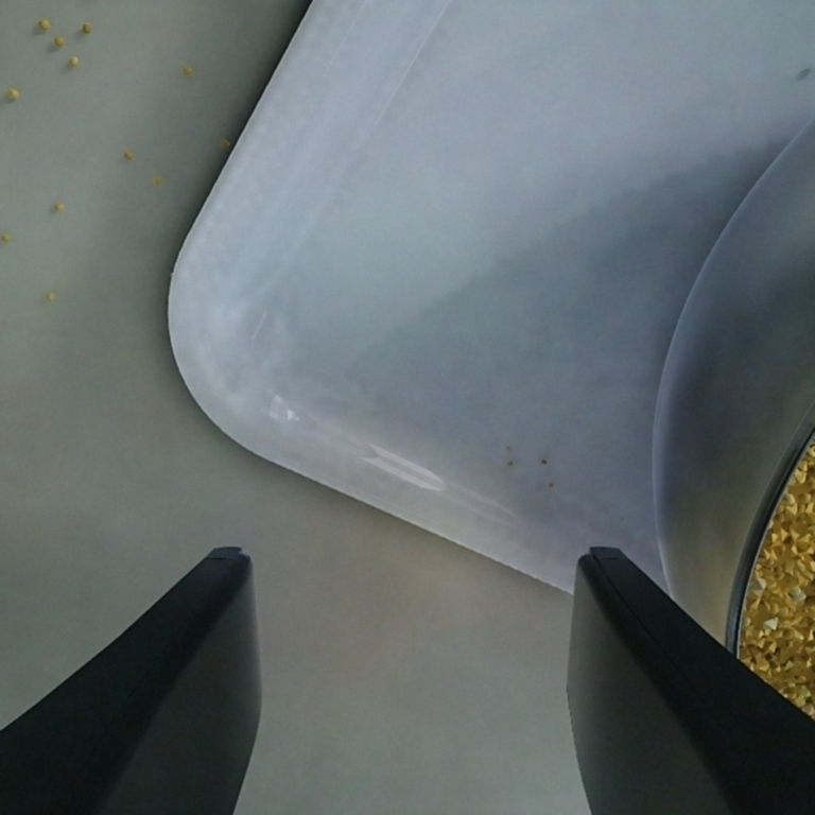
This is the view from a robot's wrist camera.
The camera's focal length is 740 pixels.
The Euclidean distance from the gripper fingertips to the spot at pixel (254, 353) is 0.07 metres.
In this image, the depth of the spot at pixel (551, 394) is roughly 0.16 metres.
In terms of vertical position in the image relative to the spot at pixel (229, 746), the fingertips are further up.
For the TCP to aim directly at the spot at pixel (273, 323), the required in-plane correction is 0.03 metres to the left and 0.02 metres up.
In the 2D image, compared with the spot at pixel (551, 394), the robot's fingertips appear lower.
